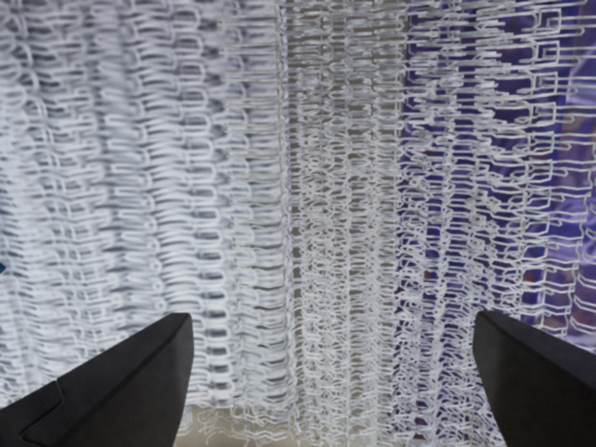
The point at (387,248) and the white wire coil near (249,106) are 2.6 inches apart.
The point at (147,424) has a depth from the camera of 3.2 inches.
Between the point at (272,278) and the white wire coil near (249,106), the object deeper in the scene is the point at (272,278).
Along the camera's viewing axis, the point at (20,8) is 6.5 inches out.
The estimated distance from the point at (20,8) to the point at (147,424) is 5.7 inches.
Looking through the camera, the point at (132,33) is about 6.6 inches away.
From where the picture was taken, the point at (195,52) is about 6.7 inches away.
